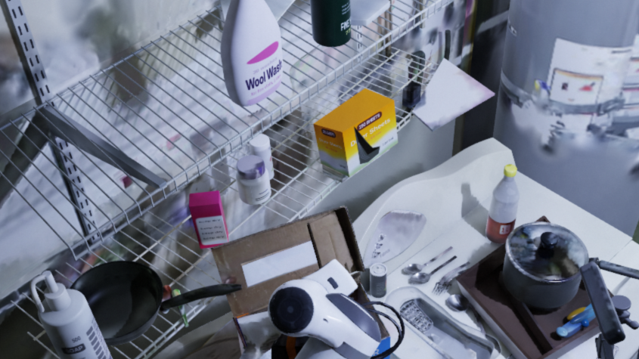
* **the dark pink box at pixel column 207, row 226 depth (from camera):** 1.57 m
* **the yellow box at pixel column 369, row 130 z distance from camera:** 1.71 m
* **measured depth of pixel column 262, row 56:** 1.29 m
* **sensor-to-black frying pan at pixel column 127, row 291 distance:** 1.53 m
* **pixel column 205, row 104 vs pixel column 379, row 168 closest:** Pixel column 205, row 104
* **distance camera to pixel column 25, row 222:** 1.48 m
